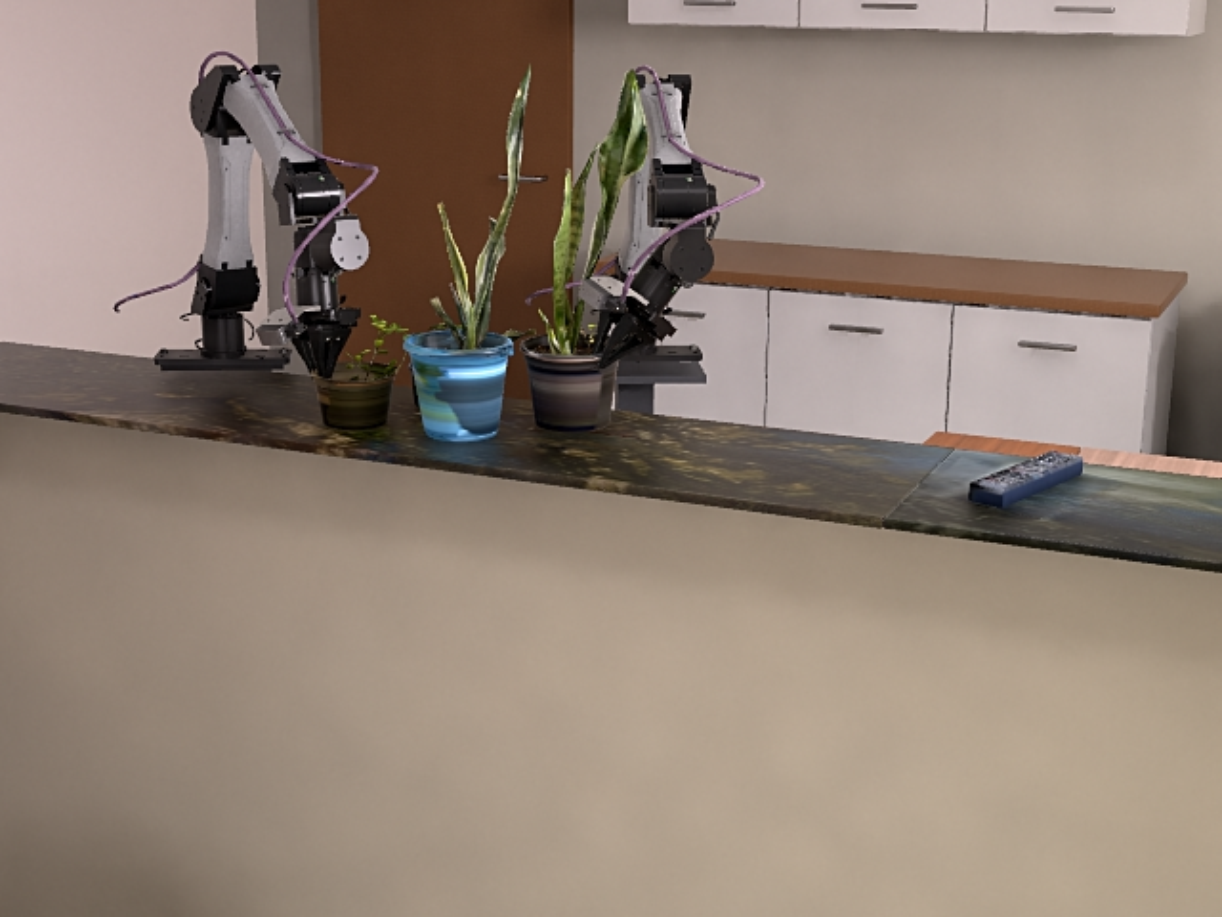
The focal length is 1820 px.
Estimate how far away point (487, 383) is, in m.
2.35
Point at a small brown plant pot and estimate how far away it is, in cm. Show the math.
Position in the image: (350, 381)
Opposite edges: (316, 389), (391, 389)
Apparent size = 391 - 316 = 75 px
Actual size: about 9.9 cm
Depth = focal length * actual size / apparent size = 1820 * 9.9 / 75 = 240.2 cm
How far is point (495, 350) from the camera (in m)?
2.34
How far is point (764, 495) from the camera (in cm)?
214.6
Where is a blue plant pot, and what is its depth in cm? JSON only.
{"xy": [470, 384], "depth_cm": 234.4}
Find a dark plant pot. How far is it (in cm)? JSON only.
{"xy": [575, 371], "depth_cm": 239.4}
